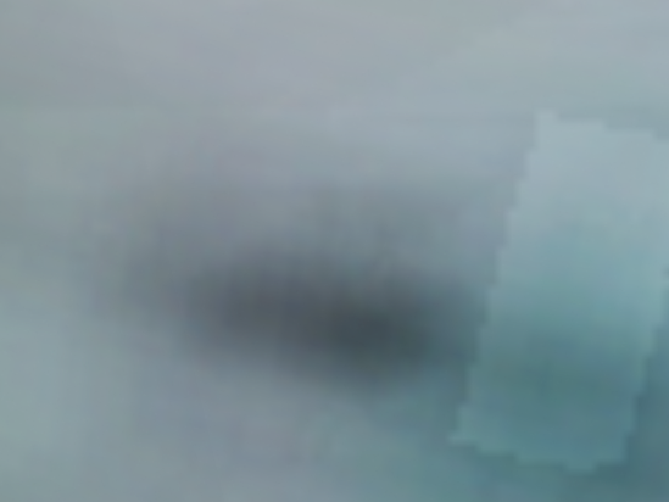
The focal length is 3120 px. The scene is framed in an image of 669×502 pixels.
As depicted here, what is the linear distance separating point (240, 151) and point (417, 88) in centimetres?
3.2

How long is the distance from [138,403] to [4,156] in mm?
50

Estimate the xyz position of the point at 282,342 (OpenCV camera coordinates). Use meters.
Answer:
(-0.009, 0.015, 0.517)

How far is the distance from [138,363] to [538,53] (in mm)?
93

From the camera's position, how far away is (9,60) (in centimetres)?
50.1

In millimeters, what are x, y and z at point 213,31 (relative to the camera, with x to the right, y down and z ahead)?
(-19, -35, 490)

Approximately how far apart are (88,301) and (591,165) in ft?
0.298

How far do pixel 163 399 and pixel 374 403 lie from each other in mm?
37

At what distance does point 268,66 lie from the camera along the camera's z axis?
1.611 ft

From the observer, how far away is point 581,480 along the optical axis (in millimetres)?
517

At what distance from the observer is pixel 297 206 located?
503mm

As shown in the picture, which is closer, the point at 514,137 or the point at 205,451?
the point at 514,137

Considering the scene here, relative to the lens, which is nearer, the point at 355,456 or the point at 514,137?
the point at 514,137

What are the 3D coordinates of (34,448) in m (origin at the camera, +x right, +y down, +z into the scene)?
(-0.052, 0.034, 0.540)

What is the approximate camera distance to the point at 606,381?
507mm

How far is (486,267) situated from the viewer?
501mm

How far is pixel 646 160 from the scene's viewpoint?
0.485 meters

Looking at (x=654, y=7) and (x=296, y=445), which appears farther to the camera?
(x=296, y=445)

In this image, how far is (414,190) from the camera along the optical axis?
497 millimetres

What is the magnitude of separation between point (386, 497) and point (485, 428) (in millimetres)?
23

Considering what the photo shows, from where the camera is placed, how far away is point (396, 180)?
0.496m
